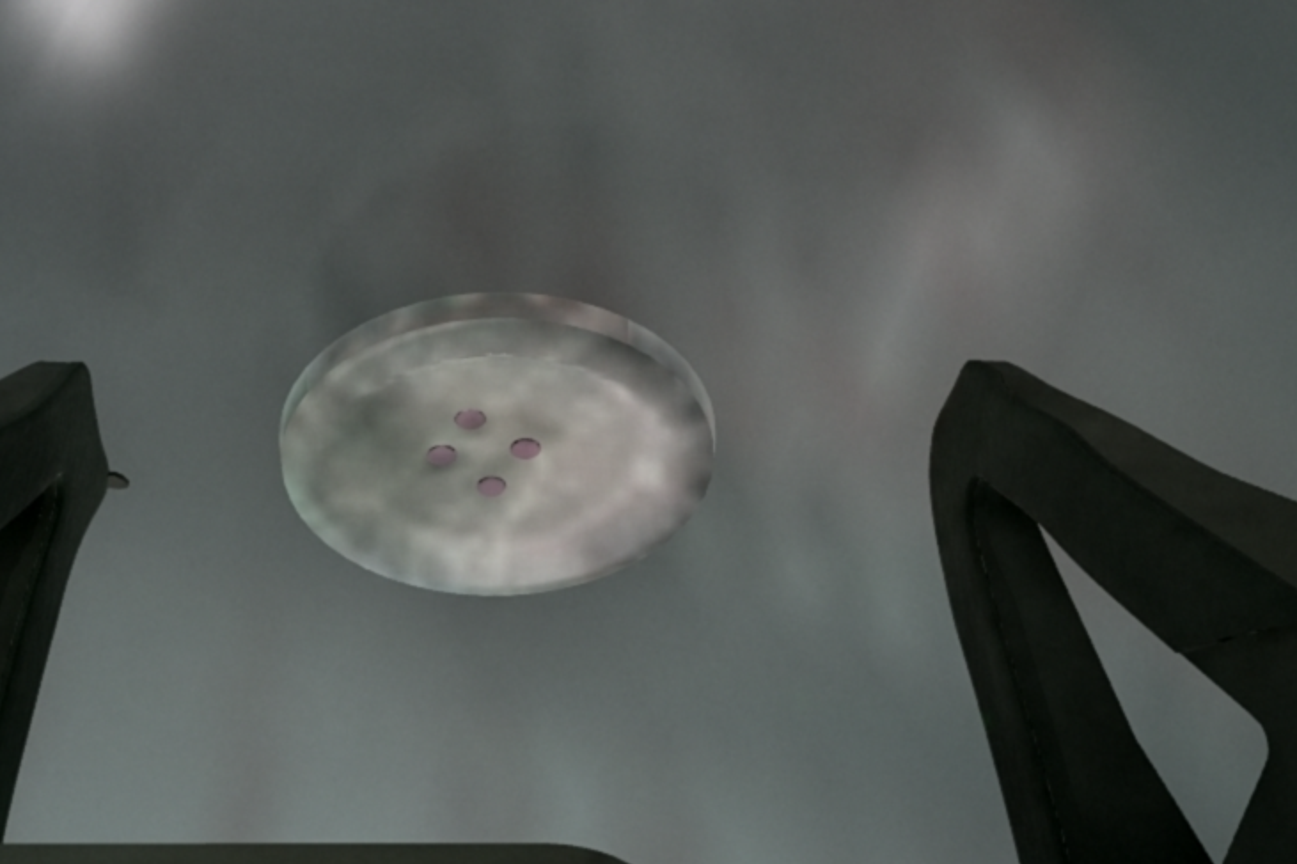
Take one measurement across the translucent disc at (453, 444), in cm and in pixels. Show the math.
Physical size ≈ 4.5 cm
Endpoints: (278, 444), (714, 444)
Size in the image = 714 − 278 = 436 px
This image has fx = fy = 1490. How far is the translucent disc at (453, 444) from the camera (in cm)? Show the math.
Depth = focal length × physical size / size in the image = 1490 × 4.5 / 436 = 15.4 cm
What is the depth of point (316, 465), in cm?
15.3
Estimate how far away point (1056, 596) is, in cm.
13.2
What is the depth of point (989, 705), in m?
0.132
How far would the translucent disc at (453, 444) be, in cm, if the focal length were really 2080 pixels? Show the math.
Depth = focal length × physical size / size in the image = 2080 × 4.5 / 436 = 21.5 cm
